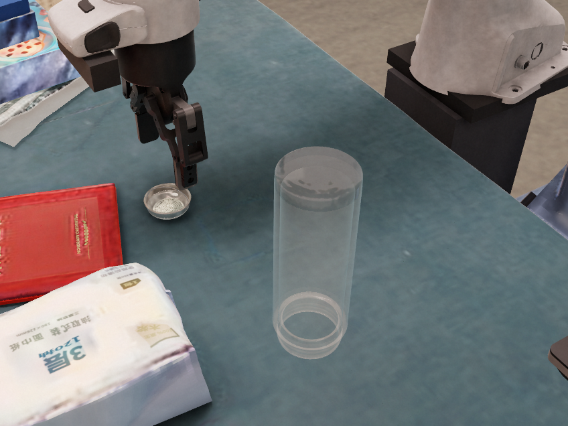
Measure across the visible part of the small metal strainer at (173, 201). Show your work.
True size ~ 5.0 cm
Edges: (144, 201), (190, 201)
Apparent size = 190 - 144 = 46 px
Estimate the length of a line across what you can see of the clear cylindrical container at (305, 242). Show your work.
True size ~ 6.5 cm
Edges: (273, 252), (354, 253)
Apparent size = sqrt((354 - 273)**2 + (253 - 252)**2) = 81 px
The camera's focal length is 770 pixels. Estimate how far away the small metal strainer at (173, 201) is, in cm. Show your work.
Distance from the camera = focal length * true size / apparent size = 770 * 5.0 / 46 = 83.7 cm
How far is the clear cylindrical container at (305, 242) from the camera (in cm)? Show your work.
Distance from the camera = focal length * true size / apparent size = 770 * 6.5 / 81 = 61.8 cm
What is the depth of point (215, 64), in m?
1.064
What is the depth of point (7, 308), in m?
0.738
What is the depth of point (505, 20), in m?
0.906
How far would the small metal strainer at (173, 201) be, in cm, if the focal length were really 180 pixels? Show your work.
Distance from the camera = focal length * true size / apparent size = 180 * 5.0 / 46 = 19.6 cm
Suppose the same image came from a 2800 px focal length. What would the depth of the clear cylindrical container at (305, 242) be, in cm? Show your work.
Distance from the camera = focal length * true size / apparent size = 2800 * 6.5 / 81 = 224.7 cm
